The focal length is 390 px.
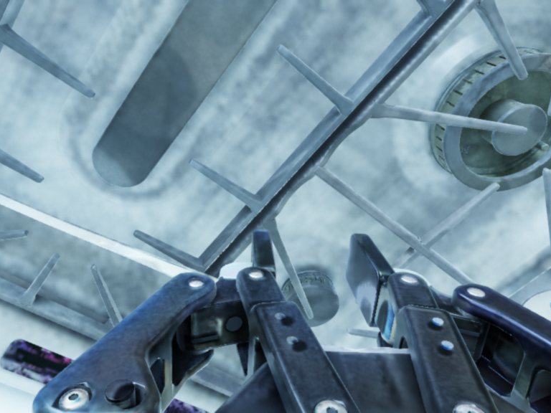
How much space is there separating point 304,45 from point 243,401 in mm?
299

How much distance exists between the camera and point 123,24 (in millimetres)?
296

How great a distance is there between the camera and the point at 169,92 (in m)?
0.290

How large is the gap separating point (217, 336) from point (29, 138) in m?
0.309

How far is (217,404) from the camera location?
0.414 m

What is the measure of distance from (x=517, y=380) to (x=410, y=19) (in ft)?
0.959

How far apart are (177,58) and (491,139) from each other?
0.259 m

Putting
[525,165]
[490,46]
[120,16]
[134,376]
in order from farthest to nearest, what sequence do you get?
[525,165] → [490,46] → [120,16] → [134,376]

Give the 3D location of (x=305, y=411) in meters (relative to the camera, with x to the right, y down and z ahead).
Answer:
(0.005, 0.036, 0.070)

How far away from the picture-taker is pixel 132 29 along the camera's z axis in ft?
0.964

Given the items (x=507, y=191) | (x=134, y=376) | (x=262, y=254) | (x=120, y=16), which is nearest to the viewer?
(x=134, y=376)

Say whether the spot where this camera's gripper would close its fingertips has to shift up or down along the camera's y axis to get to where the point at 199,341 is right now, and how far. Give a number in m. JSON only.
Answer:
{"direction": "down", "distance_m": 0.020}

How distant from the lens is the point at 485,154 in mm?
373

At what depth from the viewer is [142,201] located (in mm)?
375

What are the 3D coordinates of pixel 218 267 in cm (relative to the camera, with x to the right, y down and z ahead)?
(-5.0, 5.2, 33.6)

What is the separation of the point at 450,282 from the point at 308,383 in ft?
1.381

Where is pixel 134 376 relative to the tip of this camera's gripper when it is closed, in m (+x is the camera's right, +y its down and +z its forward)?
(-0.042, 0.015, -0.093)

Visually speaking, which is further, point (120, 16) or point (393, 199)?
point (393, 199)

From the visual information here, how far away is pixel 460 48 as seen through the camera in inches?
13.10

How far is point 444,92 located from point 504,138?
60 millimetres

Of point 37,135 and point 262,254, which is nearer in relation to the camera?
point 262,254

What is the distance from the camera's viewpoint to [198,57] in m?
0.280

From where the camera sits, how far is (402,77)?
268 mm

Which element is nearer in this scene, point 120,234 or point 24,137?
point 24,137

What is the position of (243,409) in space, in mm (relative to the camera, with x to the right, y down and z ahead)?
(-6, 40, 77)

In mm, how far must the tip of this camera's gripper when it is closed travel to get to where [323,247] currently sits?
257

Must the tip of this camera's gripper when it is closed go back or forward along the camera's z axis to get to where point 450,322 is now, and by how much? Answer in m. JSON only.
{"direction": "back", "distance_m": 0.073}
